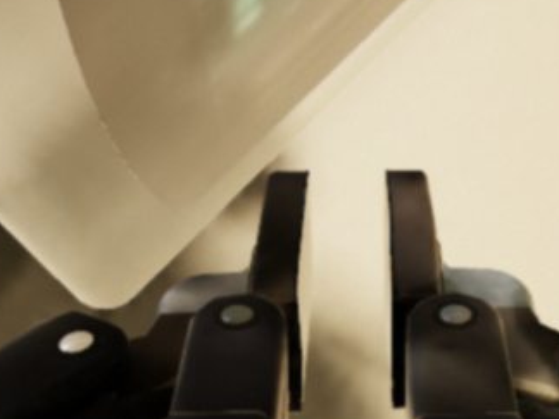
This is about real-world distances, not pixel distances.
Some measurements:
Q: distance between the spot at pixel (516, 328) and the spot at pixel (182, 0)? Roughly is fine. Estimated: 13 cm.
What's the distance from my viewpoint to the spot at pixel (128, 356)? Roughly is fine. Estimated at 12 cm.
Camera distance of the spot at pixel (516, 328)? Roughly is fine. 12 cm.
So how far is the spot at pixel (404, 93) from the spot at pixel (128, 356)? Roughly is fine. Estimated: 31 cm.
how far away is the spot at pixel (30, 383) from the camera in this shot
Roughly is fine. The camera is 11 cm from the spot at pixel (30, 383).
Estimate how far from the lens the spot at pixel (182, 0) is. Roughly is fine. The camera is 22 cm from the spot at pixel (182, 0).
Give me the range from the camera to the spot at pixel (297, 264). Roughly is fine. About 14 cm from the camera.
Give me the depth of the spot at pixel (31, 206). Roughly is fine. Somewhere near 24 cm.
